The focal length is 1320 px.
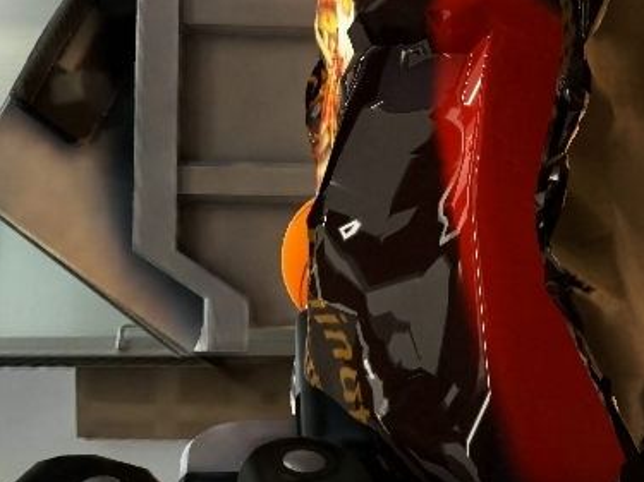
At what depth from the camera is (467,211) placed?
12.9 cm

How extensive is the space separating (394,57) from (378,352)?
3.1 cm

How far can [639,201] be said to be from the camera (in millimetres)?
147

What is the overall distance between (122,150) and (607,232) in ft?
2.61

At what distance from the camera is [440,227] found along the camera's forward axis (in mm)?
132

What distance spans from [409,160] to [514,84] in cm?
1.3

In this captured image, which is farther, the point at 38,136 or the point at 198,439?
the point at 38,136

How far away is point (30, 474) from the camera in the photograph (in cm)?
11.6

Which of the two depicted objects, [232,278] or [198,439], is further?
[232,278]

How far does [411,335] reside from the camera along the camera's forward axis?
0.13 meters

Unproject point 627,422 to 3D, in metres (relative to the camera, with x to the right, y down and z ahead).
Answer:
(0.028, 0.017, 0.126)

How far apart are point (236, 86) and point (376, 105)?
0.78 metres

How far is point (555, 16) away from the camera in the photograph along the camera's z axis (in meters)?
0.14

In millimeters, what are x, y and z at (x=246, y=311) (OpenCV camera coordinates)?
(-51, 47, 887)

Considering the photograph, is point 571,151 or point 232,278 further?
point 232,278

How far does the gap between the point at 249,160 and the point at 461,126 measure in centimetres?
78.3

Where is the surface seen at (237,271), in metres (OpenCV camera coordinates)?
(-0.057, 0.021, 0.904)

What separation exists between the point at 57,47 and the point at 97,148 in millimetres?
74

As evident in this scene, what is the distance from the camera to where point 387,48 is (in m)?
0.14

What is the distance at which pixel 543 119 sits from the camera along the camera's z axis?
0.432ft

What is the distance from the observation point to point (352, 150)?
13.9 cm
